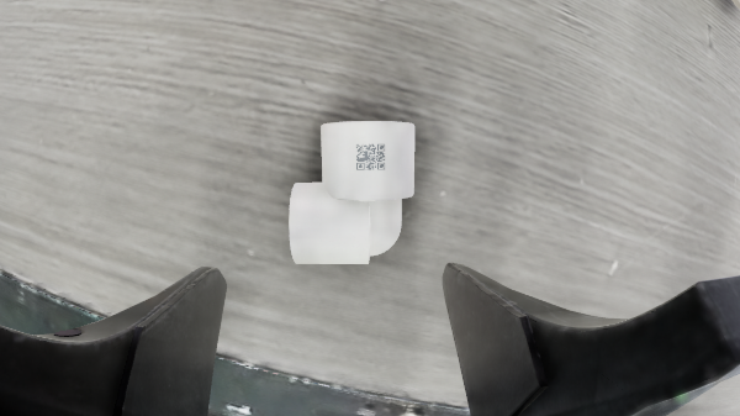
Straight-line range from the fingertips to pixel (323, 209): 2 centimetres.
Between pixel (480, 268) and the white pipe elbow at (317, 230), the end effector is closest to the white pipe elbow at (317, 230).
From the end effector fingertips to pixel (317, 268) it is 5 centimetres.
